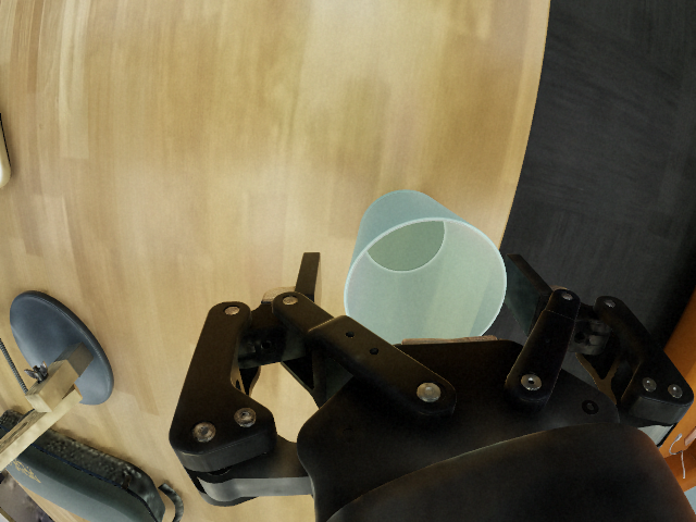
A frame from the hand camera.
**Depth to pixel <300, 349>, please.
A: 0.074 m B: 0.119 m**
B

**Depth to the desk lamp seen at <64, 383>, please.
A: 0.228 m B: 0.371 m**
A

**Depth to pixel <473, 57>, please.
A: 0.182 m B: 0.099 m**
A

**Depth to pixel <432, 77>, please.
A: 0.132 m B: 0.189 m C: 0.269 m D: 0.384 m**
B

